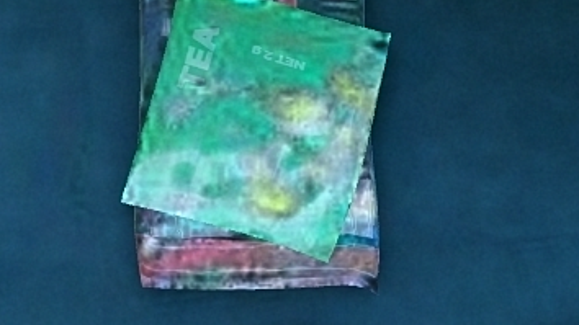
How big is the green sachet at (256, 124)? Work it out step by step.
Actual span ≈ 9.7 cm
Endpoints: (229, 228), (289, 5)
Span in pixels = √((289 - 229)² + (228 - 5)²) = 231 px
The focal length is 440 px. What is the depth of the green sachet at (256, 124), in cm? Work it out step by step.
Depth = focal length × actual span / span in pixels = 440 × 9.7 / 231 = 18.5 cm
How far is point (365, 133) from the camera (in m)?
0.180
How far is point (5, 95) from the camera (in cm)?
20.1
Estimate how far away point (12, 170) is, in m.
0.199
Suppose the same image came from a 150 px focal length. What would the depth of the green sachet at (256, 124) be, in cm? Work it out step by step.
Depth = focal length × actual span / span in pixels = 150 × 9.7 / 231 = 6.3 cm
